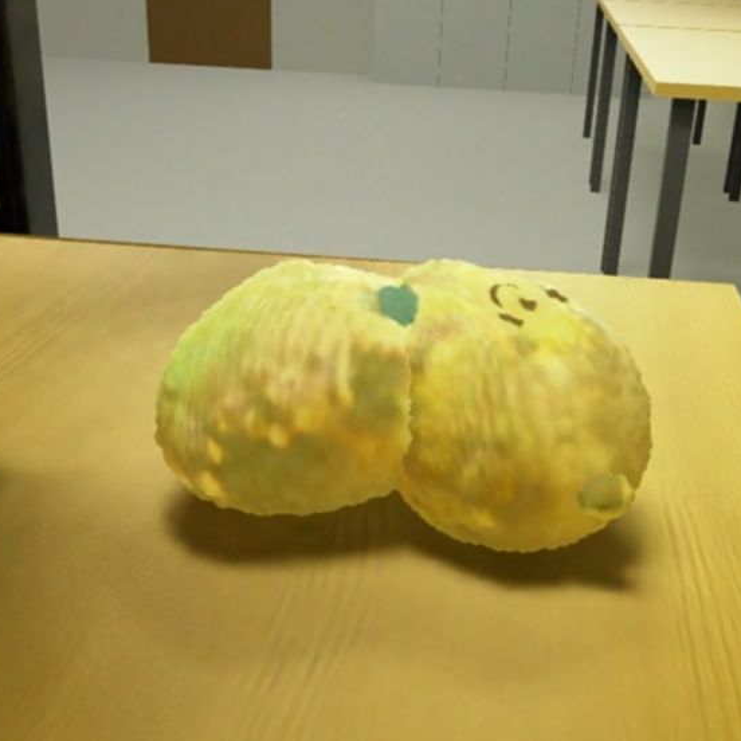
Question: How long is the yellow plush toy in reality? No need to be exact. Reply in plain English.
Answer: around 0.19m

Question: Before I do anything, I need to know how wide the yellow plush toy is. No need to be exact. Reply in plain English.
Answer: I'd say 0.10m.

